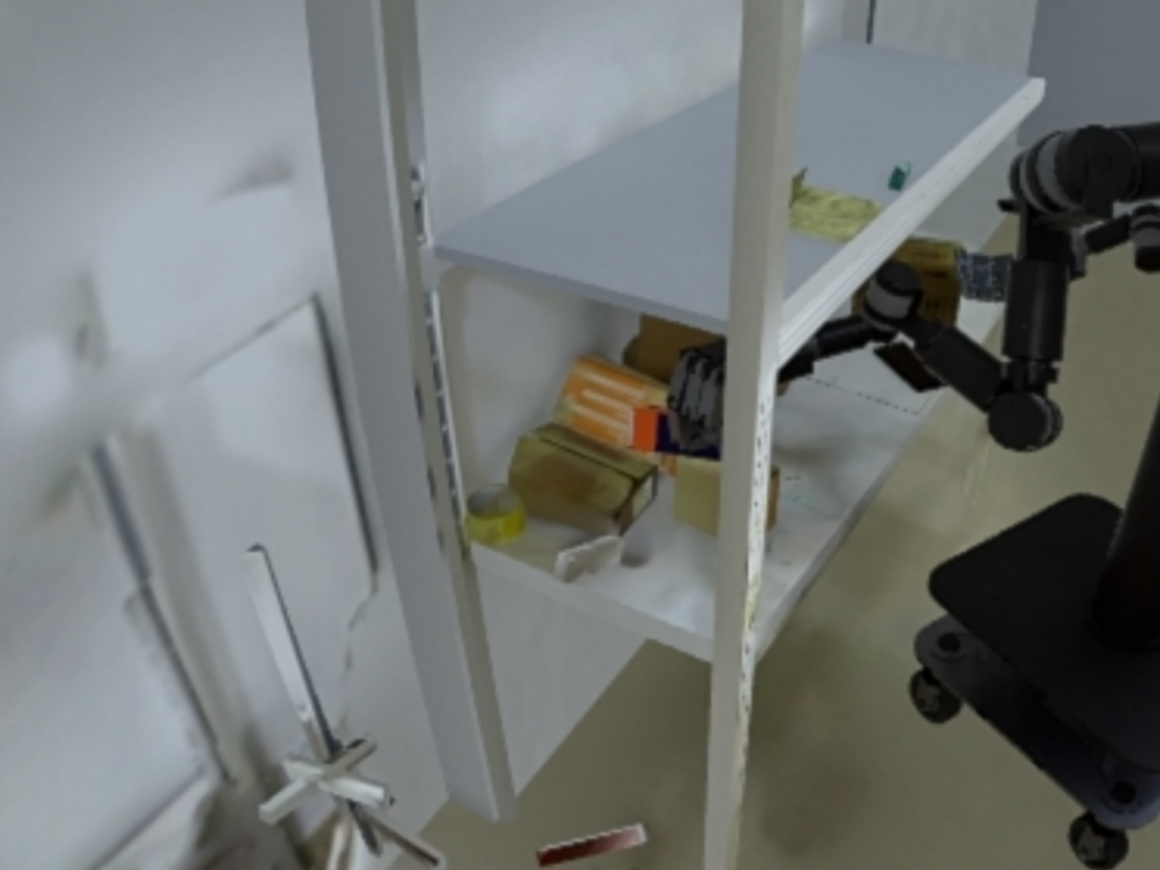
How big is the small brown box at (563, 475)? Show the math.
Actual size: about 22.0 cm
Endpoints: (512, 455), (644, 508)
Apparent size = sqrt((644 - 512)^2 + (508 - 455)^2) = 142 px
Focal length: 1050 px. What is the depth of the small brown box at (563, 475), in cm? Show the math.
Depth = focal length * actual size / apparent size = 1050 * 22.0 / 142 = 162.7 cm
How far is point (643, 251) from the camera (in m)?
1.25
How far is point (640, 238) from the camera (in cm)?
128.1
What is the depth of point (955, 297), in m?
2.05
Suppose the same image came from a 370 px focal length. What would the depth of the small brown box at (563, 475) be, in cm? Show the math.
Depth = focal length * actual size / apparent size = 370 * 22.0 / 142 = 57.3 cm
